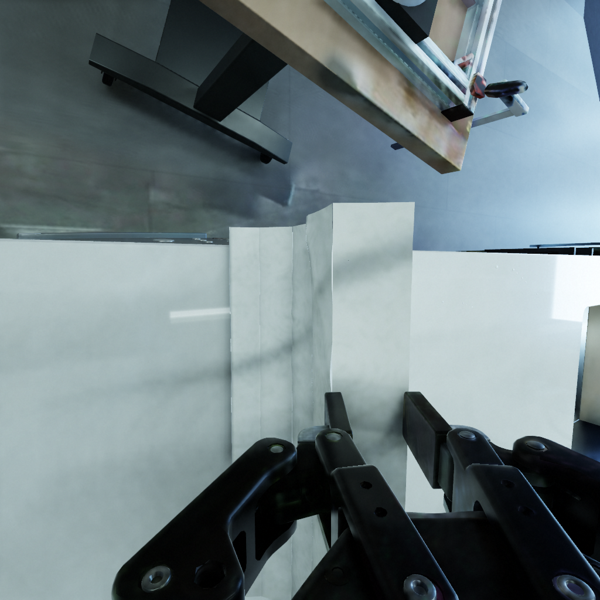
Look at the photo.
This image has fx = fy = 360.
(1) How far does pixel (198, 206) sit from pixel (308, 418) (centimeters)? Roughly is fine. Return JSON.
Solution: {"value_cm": 98}
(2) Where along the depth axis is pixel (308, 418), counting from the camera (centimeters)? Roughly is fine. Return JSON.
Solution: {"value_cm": 24}
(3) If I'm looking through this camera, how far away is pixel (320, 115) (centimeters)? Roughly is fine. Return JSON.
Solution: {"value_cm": 132}
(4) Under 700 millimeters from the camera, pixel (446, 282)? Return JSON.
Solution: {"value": true}
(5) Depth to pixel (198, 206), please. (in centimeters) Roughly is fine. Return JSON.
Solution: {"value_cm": 110}
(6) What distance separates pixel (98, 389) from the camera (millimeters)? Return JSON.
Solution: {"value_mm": 224}
